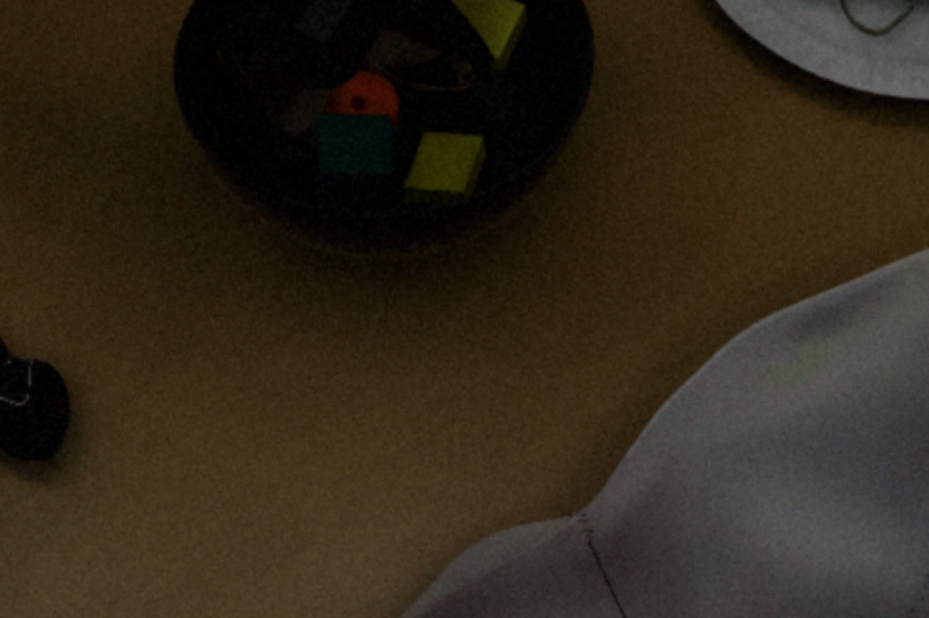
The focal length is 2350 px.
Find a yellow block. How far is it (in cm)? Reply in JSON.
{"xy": [453, 171], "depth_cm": 97.8}
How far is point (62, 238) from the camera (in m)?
0.977
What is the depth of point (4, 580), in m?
0.875
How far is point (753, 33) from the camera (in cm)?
102.9
